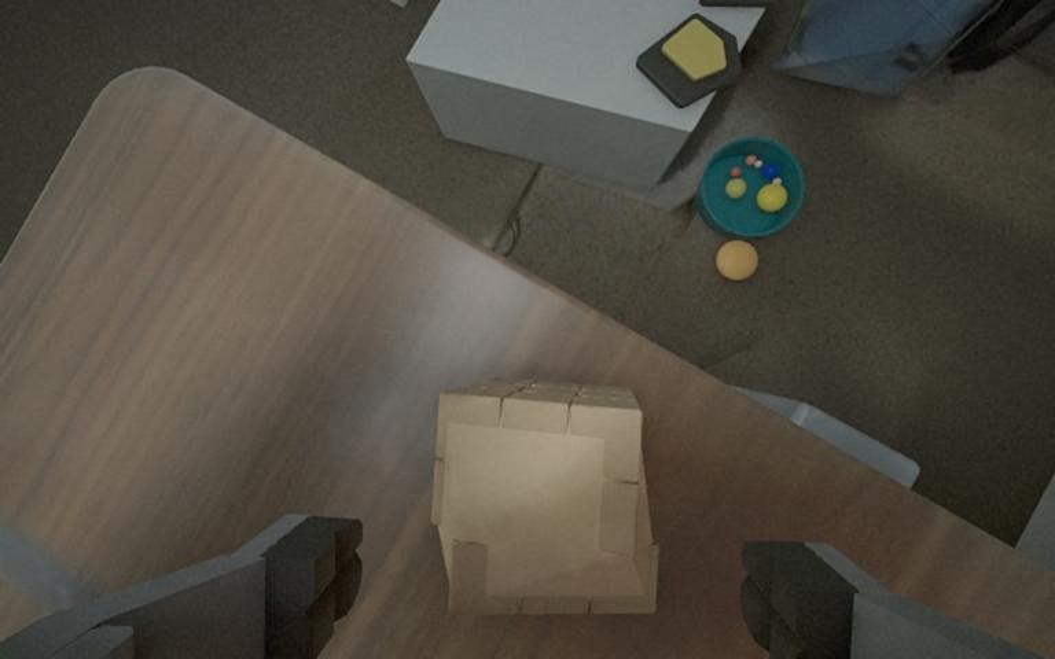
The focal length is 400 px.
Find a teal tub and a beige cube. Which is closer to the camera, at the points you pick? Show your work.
Teal tub: at (752, 221), depth: about 101.0 cm
Beige cube: at (529, 493), depth: about 10.2 cm
Depths: 10.2 < 101.0
Answer: beige cube
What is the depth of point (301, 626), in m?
0.067
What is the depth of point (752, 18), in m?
0.736
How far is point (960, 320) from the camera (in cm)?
97.9
